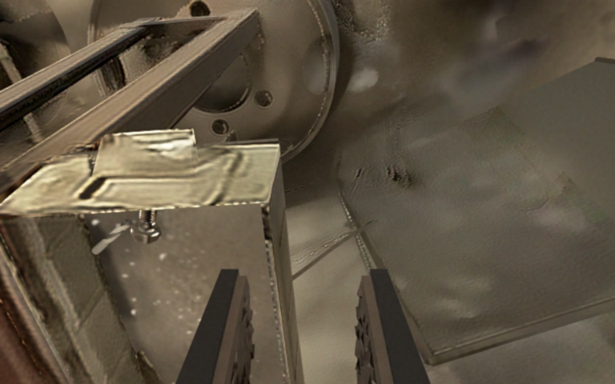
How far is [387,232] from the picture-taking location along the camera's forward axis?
0.980 metres

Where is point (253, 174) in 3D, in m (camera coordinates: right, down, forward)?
(-0.026, -0.008, 0.219)

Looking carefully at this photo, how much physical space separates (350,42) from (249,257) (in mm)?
912

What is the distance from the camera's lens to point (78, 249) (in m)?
0.278

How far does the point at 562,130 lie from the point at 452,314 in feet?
1.734

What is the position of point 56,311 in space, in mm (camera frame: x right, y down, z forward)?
(-139, 66, 252)

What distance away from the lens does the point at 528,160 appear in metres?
0.940

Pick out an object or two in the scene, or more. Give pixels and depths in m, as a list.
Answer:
- metal stand [170, 80]: 0.471 m

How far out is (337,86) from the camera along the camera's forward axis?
114.5cm

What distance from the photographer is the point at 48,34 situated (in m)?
1.095

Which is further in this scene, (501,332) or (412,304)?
(412,304)

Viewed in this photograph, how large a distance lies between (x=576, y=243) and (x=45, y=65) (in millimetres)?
1214

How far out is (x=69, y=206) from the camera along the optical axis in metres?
0.208

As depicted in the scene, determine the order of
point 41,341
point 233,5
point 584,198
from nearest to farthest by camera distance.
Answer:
point 41,341, point 584,198, point 233,5

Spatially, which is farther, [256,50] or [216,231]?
[256,50]

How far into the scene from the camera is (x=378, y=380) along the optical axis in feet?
0.255

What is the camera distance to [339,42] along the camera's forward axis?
1.076 m

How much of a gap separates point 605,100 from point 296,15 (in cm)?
68.8
